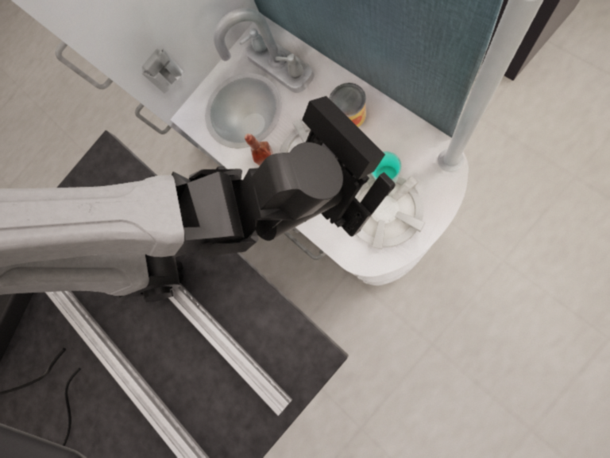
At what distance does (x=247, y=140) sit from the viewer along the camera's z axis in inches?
24.03

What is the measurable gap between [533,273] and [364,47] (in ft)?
2.606

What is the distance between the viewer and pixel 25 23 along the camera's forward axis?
5.310 feet

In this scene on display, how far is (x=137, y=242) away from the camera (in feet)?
1.030

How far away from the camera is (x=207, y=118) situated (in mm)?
754

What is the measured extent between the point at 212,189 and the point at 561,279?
3.377 ft

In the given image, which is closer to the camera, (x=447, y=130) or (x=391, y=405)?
(x=447, y=130)

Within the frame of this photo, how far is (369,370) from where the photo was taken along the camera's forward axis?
1063 mm

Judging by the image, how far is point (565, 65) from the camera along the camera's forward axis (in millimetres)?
1100

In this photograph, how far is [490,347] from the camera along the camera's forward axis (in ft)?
3.307

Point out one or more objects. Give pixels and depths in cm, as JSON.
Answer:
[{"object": "door", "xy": [58, 56], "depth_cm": 57.8}, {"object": "reddish-brown bottle", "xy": [262, 153], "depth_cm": 65.6}, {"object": "tap handle", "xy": [292, 66], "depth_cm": 68.4}, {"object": "spout", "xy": [226, 20], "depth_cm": 59.1}]

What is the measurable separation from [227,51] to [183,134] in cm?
25.4

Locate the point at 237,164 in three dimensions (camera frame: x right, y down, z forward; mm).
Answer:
(-132, -126, 722)

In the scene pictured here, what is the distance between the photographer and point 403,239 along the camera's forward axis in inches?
24.37

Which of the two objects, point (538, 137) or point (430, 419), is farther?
point (538, 137)

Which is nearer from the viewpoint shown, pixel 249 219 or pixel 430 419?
pixel 249 219

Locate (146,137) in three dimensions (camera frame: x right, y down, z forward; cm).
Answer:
(-58.7, -34.0, 137.3)

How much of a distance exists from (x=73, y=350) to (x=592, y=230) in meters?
1.236
